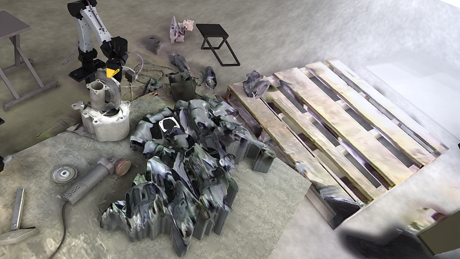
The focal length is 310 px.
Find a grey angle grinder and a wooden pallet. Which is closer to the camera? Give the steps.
Grey angle grinder: at (81, 190), depth ≈ 122.1 cm
Wooden pallet: at (413, 149), depth ≈ 186.5 cm
Compare the depths: 122.1 < 186.5
Closer to the camera: grey angle grinder
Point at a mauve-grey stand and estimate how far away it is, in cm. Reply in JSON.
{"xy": [11, 23], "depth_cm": 158.4}
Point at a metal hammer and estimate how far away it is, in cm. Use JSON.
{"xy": [11, 237], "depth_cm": 106.8}
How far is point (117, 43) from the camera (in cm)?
138.4
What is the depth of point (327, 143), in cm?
175.9
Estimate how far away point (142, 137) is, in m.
1.409
